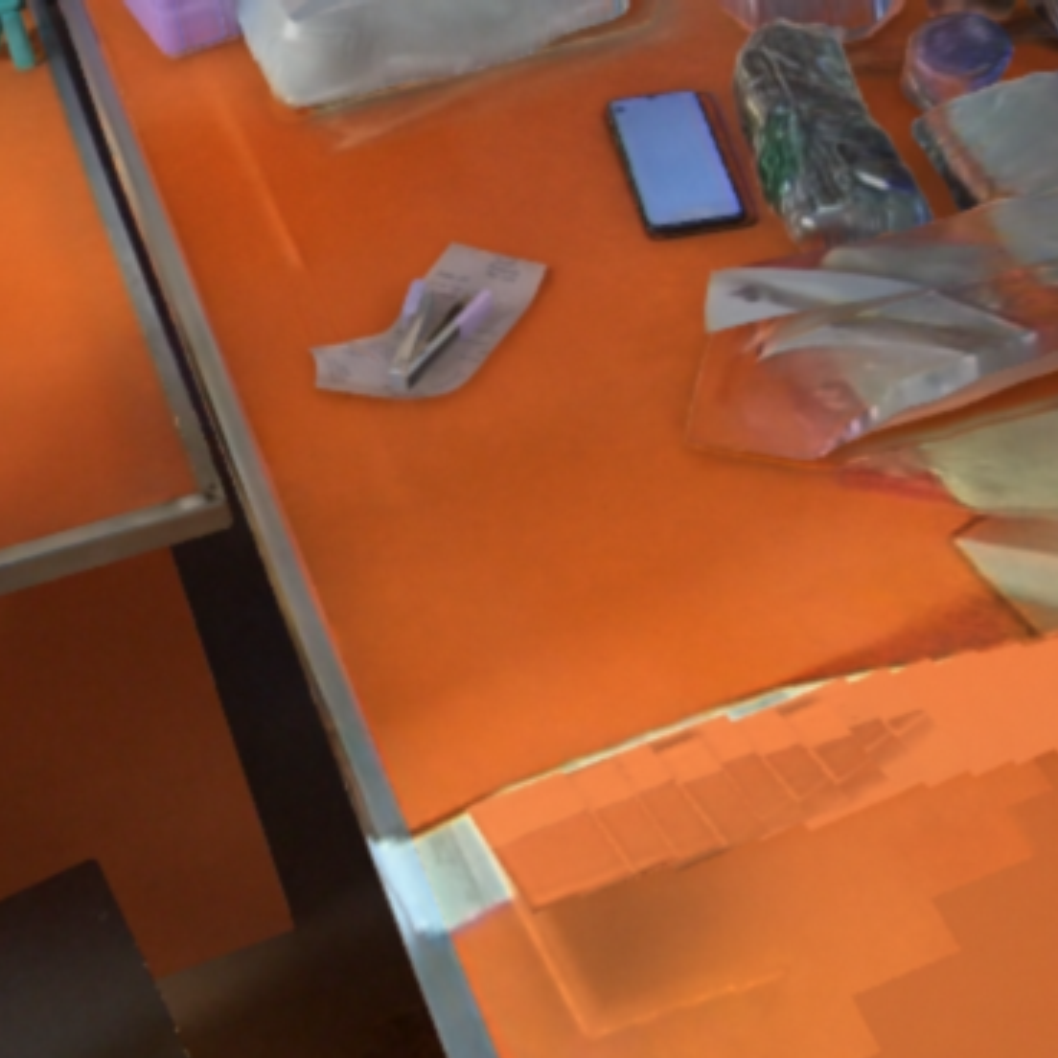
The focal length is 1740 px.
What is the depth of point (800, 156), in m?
1.299
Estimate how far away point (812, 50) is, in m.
1.364
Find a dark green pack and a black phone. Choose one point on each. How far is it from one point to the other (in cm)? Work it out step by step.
Dark green pack: at (800, 67), depth ≈ 135.6 cm
Black phone: at (654, 159), depth ≈ 137.5 cm
Offset in the image plane ≈ 13.3 cm
Depth offset = 137.5 - 135.6 = 1.9 cm
Distance = sqrt(offset in the image plane^2 + depth offset^2) = sqrt(13.3^2 + 1.9^2) = 13.4 cm
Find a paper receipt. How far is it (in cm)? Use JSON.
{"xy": [458, 274], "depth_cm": 128.9}
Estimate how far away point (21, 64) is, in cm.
159.5
